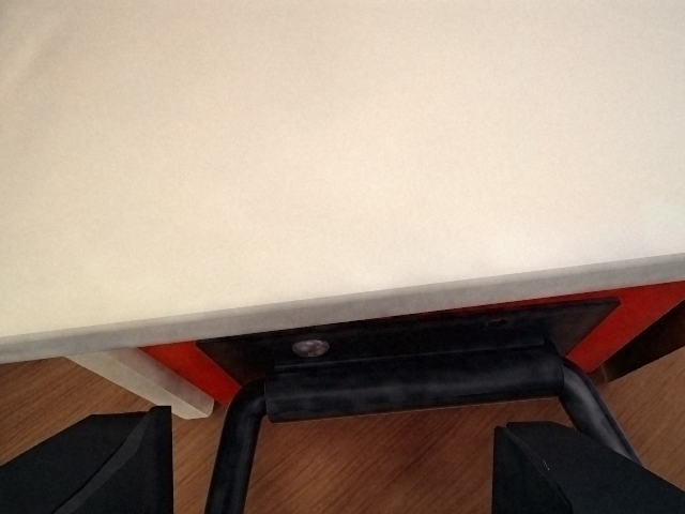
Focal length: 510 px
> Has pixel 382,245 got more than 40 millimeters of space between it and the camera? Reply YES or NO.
YES.
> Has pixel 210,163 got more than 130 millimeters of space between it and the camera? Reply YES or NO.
NO.
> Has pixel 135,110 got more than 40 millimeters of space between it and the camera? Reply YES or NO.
YES.
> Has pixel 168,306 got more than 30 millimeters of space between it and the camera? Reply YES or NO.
YES.
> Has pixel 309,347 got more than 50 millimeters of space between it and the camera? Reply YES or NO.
YES.
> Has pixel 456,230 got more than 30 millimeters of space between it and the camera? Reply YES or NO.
YES.
